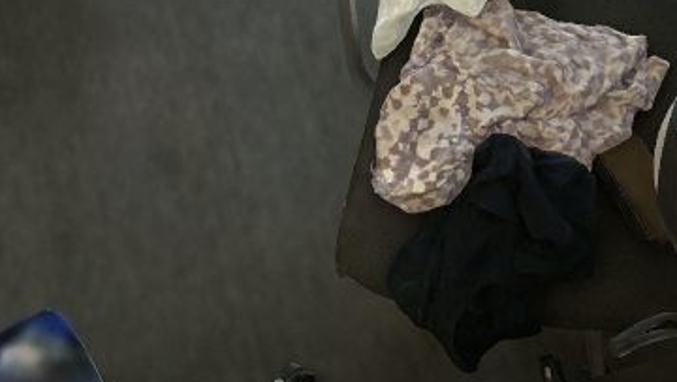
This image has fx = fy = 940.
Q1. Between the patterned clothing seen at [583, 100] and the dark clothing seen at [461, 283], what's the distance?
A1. Looks like 274 mm.

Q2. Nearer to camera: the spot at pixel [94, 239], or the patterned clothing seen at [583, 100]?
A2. Should be the patterned clothing seen at [583, 100].

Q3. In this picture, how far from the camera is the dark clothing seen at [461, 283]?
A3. Roughly 1127 mm from the viewpoint.

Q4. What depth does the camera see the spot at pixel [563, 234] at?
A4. 1067 mm, roughly.

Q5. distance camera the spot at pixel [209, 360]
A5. Its depth is about 2009 mm.

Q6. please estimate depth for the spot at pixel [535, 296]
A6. Around 1116 mm.

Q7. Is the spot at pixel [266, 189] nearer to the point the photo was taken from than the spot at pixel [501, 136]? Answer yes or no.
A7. No.

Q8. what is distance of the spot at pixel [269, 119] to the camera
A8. Roughly 2156 mm from the viewpoint.

